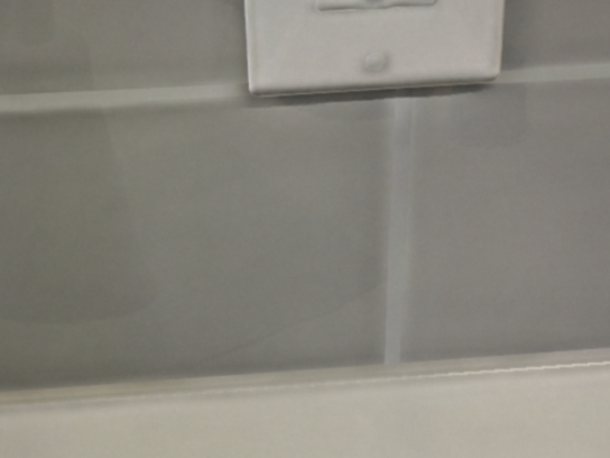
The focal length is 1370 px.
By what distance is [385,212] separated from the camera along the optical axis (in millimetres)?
406

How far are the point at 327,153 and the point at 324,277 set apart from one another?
43 mm

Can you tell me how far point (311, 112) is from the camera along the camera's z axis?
1.267ft

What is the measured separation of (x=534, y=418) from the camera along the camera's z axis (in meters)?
0.446

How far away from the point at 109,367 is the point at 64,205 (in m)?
0.060

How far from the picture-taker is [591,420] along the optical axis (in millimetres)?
449

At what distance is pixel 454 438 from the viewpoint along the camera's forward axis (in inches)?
17.61

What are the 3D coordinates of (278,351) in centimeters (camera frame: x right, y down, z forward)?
(-0.8, 3.9, 43.0)

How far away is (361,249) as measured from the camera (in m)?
0.413

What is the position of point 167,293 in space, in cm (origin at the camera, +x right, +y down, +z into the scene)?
(-4.1, 2.0, 41.4)

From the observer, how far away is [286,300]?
16.53 inches

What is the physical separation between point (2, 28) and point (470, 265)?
0.155 m

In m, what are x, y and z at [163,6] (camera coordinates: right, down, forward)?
(-0.037, -0.058, 0.365)

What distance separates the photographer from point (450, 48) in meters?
0.370

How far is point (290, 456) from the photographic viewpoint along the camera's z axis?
1.458ft
